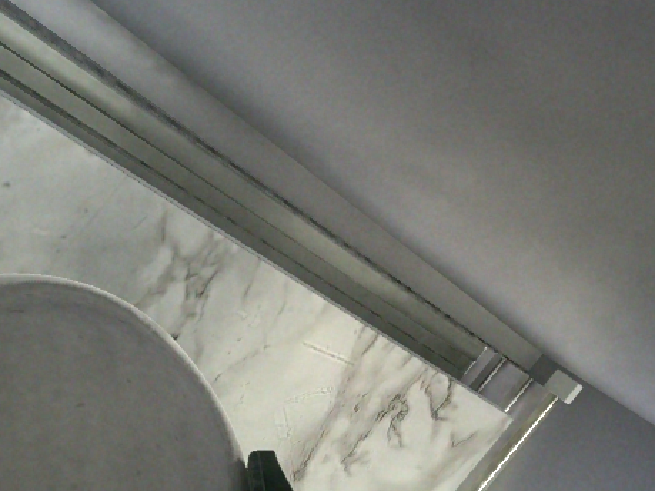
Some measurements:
> From this vantage point, how far off is the point at (363, 353) (m)? Return JSON.
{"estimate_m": 0.326}
> From this vantage point, how far off is the point at (50, 404) (m)? Return JSON.
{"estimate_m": 0.102}
> From this vantage point, how far off is the point at (207, 160) (m)? Return JSON.
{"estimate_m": 0.272}
> From this vantage point, how far off is the point at (106, 280) (m)? Return JSON.
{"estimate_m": 0.254}
> From this vantage point, how far off is the point at (461, 427) (m)? Return JSON.
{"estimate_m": 0.377}
> From this vantage point, how far off is the point at (93, 383) (m)? Return JSON.
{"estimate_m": 0.110}
> So how far is the point at (93, 383) from the point at (207, 160) (m)? Return JSON.
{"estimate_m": 0.173}
> Checking: how far is the point at (540, 49) from my camera right now (m)? Return JSON.
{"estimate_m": 0.057}
